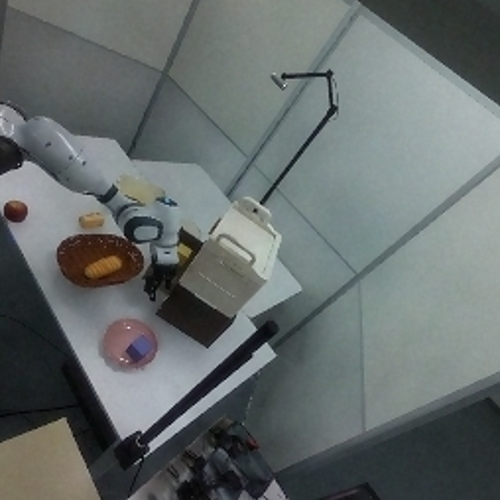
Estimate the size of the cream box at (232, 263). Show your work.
Actual span ≈ 44.6 cm
Edges: (207, 302), (268, 210)
Apparent span = √((268 - 207)² + (302 - 210)²) = 110 px
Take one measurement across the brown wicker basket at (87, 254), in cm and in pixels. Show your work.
Actual span ≈ 33.1 cm
Edges: (57, 260), (143, 260)
Apparent span = 143 - 57 = 86 px
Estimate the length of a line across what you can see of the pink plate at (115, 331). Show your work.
Actual span ≈ 18.6 cm
Edges: (104, 343), (156, 343)
Apparent span = 156 - 104 = 52 px
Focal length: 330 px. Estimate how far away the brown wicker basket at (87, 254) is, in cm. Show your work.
Depth = focal length · actual span / apparent span = 330 · 33.1 / 86 = 127.0 cm
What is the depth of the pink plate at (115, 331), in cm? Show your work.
Depth = focal length · actual span / apparent span = 330 · 18.6 / 52 = 118.0 cm
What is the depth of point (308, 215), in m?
2.038
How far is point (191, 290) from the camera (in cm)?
123.7
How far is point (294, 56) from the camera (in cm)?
187.9
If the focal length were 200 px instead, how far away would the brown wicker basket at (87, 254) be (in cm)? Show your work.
Depth = focal length · actual span / apparent span = 200 · 33.1 / 86 = 77.0 cm
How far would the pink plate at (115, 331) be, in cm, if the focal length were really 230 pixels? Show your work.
Depth = focal length · actual span / apparent span = 230 · 18.6 / 52 = 82.3 cm
